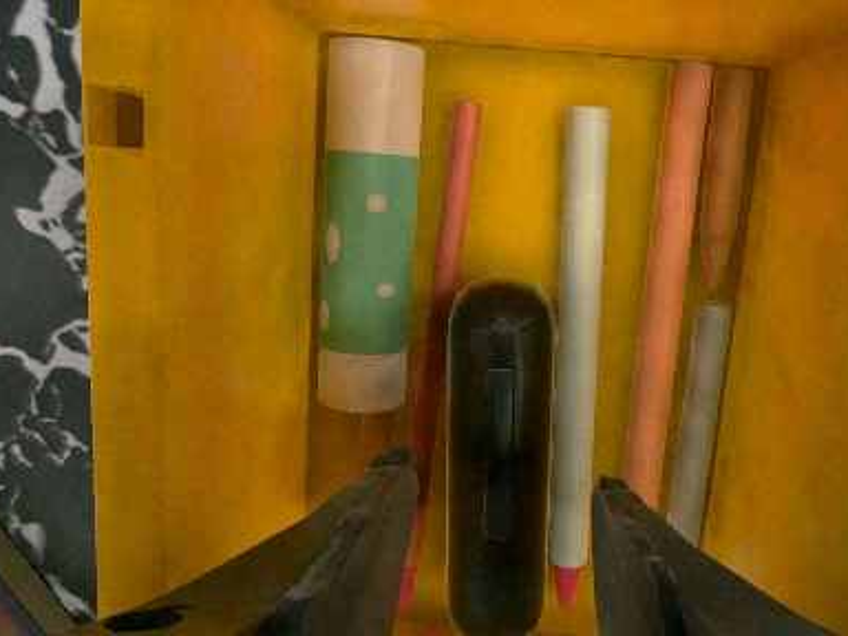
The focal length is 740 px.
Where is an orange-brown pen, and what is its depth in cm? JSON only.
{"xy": [716, 244], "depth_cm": 16.5}
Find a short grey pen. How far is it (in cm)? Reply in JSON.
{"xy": [703, 403], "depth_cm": 17.1}
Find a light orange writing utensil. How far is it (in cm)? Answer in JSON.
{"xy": [650, 405], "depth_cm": 17.0}
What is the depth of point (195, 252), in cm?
10.6
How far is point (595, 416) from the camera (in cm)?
17.9
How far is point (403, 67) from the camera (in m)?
0.148
